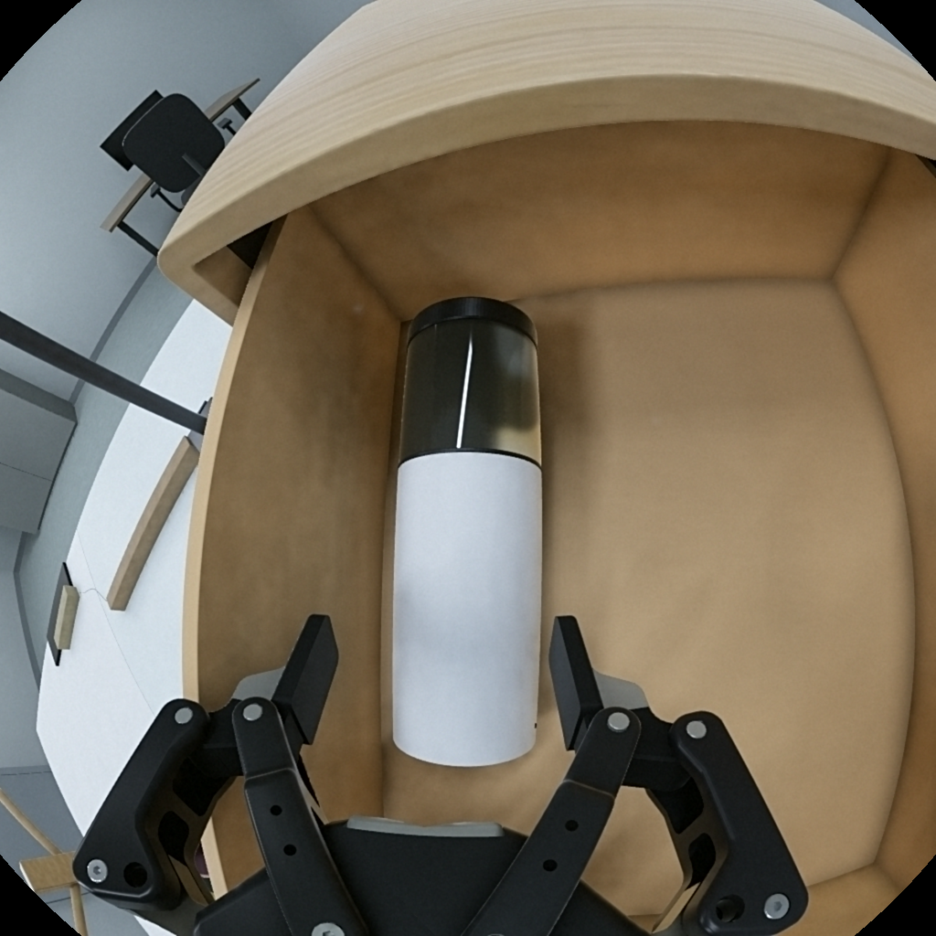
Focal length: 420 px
- How far must I push the gripper forward so the fingertips line up with the white cylinder bottle seen at <491, 568>? [meters]
- 0.011 m
- How far should the end effector advance along its axis to be level with the surface at <773, 185>? [meters]
- 0.057 m
- Tell me the sideways offset of the white cylinder bottle seen at <491, 568> relative to the end effector. [meters]
- right: 0.016 m
- What's the left-right and up-down distance between where the gripper is pointing and the surface at <335, 292>? [meters]
- left: 0.055 m, up: 0.109 m
